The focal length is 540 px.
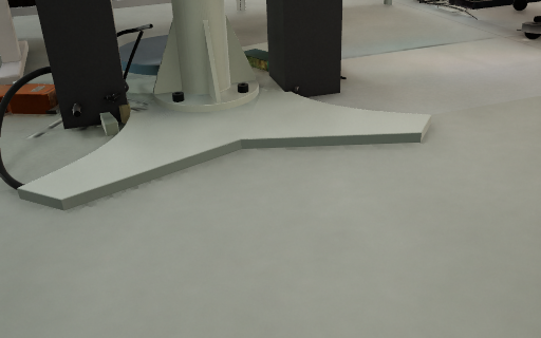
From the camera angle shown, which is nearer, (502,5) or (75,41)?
(75,41)

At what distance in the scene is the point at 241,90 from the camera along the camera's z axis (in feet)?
4.015

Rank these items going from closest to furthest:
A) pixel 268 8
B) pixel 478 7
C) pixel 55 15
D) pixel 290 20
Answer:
pixel 55 15 → pixel 290 20 → pixel 268 8 → pixel 478 7

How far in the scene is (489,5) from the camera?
2135 millimetres

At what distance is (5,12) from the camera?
1494mm

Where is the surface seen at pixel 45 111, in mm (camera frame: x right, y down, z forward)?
(-519, -133, 1249)

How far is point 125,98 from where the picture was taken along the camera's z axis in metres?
1.174

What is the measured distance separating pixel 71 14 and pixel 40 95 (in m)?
0.249

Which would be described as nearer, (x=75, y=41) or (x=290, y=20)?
(x=75, y=41)

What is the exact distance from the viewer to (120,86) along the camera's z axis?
115.9cm

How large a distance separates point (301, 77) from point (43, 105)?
0.599 metres

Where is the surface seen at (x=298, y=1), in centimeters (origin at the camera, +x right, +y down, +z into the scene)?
(6.1, -36.8, 118.5)

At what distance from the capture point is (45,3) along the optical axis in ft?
3.444

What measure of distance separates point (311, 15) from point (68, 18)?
0.513 m

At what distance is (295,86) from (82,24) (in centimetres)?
48.3

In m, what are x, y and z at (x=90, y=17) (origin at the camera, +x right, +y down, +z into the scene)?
(-0.361, -0.304, 1.083)

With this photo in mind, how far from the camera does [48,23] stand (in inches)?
41.99

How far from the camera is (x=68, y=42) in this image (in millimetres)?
1092

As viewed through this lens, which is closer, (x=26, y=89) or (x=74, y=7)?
(x=74, y=7)

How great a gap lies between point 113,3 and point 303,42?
1.110m

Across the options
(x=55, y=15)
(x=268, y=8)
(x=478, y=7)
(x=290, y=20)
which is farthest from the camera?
(x=478, y=7)

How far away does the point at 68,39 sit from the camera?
3.574 ft

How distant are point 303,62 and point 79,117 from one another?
0.515m
